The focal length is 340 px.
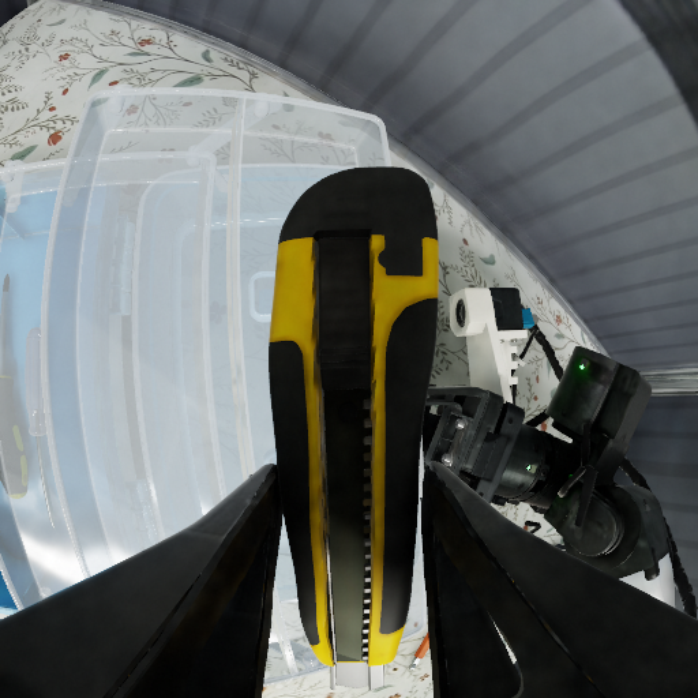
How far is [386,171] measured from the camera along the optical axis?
75mm

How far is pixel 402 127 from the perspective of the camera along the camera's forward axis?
319mm

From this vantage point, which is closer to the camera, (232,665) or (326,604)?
(232,665)

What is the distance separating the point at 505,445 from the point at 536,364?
0.253 metres

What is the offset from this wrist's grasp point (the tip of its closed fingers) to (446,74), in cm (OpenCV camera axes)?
(9.2, -29.6, 16.1)

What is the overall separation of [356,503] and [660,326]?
1.878ft

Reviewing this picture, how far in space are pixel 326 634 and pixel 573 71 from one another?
387mm

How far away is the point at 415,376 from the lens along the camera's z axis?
0.073 metres

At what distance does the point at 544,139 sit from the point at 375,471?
35.5 centimetres

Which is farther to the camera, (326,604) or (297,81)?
(297,81)

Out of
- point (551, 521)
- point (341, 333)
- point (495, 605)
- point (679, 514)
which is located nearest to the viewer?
point (495, 605)

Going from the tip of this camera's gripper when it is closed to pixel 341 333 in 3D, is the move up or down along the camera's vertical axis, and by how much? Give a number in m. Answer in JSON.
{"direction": "up", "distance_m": 0.039}

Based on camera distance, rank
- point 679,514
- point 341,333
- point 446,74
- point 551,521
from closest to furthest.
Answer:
point 341,333 → point 551,521 → point 446,74 → point 679,514

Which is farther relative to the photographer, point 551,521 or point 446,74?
point 446,74

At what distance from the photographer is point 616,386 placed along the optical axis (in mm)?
185

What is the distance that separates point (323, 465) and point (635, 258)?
460 millimetres

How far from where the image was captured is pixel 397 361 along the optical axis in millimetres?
72

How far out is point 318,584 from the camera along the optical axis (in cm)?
7.1

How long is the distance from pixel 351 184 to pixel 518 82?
292 mm

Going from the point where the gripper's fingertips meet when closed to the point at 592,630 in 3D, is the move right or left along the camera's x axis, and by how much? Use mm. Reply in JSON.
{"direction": "right", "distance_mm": 24}

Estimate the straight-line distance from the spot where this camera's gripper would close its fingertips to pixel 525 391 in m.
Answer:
0.353

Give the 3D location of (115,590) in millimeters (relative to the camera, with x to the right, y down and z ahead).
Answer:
(-27, 28, 26)

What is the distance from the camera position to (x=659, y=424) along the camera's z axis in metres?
0.432

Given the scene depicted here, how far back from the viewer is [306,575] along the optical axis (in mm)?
72

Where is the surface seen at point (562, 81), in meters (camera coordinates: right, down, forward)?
(0.187, -0.234, 0.192)

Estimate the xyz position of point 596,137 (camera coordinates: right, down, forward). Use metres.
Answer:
(0.236, -0.202, 0.221)

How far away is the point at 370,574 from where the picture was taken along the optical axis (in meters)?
0.074
